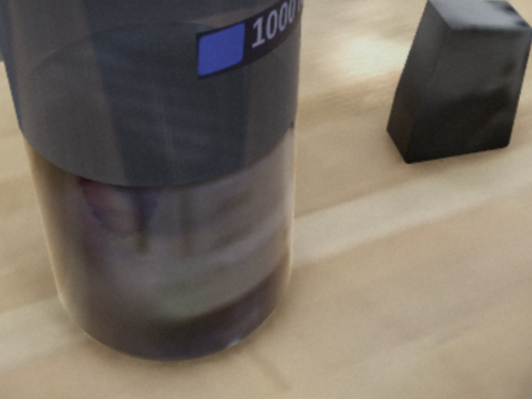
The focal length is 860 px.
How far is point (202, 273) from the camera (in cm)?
27.8
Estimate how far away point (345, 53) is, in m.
0.464
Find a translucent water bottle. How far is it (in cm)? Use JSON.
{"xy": [191, 251], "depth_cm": 26.9}
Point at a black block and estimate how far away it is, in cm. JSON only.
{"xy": [476, 88], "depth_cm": 37.8}
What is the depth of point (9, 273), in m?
0.338
